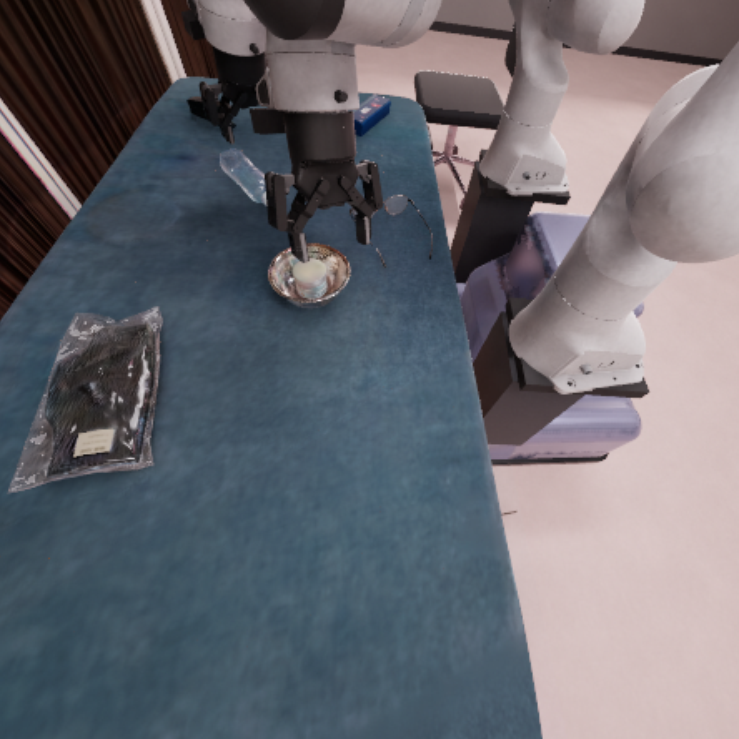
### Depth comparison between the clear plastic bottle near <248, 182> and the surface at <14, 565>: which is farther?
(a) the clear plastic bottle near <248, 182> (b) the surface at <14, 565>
a

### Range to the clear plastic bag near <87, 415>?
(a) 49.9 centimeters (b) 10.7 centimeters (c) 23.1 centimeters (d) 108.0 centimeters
a

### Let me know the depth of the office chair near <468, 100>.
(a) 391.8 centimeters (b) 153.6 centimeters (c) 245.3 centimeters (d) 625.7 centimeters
b

